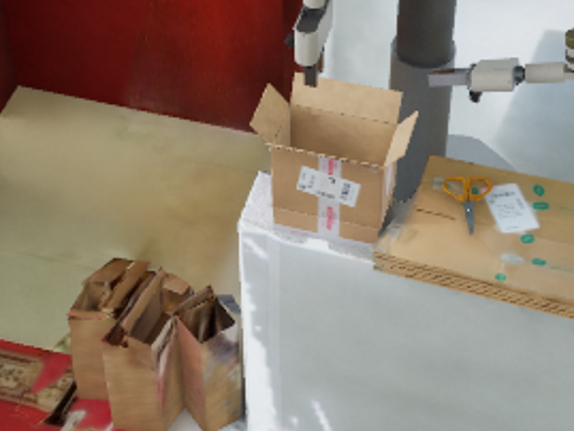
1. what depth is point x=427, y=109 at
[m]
around 3.62 m
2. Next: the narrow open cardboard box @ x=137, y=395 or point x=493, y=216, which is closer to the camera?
point x=493, y=216
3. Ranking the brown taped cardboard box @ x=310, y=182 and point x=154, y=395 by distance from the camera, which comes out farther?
point x=154, y=395
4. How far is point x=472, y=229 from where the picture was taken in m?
around 3.22 m
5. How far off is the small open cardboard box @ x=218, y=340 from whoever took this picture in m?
around 3.71 m
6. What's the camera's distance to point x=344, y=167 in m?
around 3.13 m
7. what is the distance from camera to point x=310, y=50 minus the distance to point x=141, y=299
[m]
around -0.83 m
